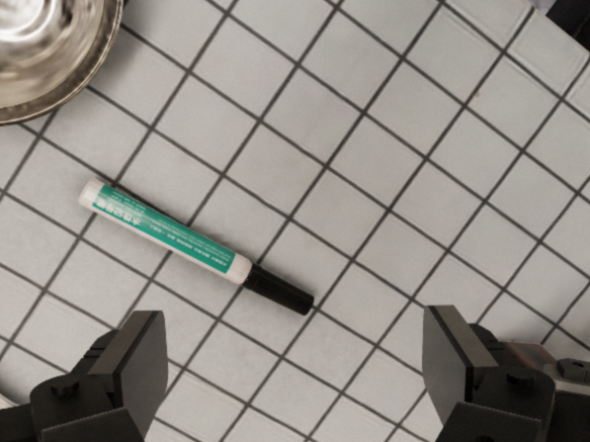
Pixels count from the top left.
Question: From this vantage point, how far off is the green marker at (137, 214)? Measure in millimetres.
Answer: The green marker at (137, 214) sits about 331 millimeters away.

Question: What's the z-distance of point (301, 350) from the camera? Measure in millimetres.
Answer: 376 millimeters from the camera.

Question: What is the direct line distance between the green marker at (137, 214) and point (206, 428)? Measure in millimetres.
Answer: Somewhere around 149 millimeters.

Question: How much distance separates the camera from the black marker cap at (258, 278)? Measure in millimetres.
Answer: Depth: 347 millimeters.

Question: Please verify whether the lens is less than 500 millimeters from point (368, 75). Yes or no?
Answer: yes

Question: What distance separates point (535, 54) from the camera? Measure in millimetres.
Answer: It's 350 millimeters away.

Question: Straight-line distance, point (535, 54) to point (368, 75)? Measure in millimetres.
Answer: Close to 102 millimeters.

